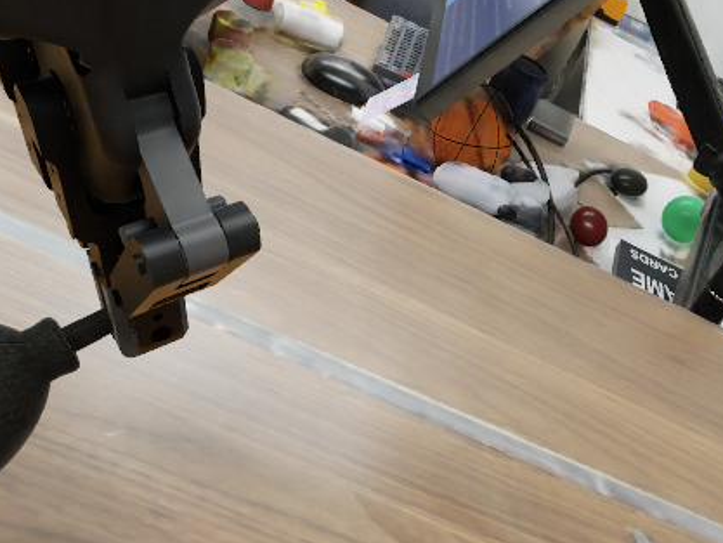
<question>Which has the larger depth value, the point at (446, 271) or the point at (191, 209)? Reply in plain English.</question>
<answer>It's the point at (446, 271).</answer>
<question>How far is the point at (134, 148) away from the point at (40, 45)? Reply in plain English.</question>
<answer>Approximately 4.0 centimeters.</answer>
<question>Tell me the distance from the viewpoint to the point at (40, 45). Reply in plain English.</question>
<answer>I'd estimate 18.9 centimeters.</answer>
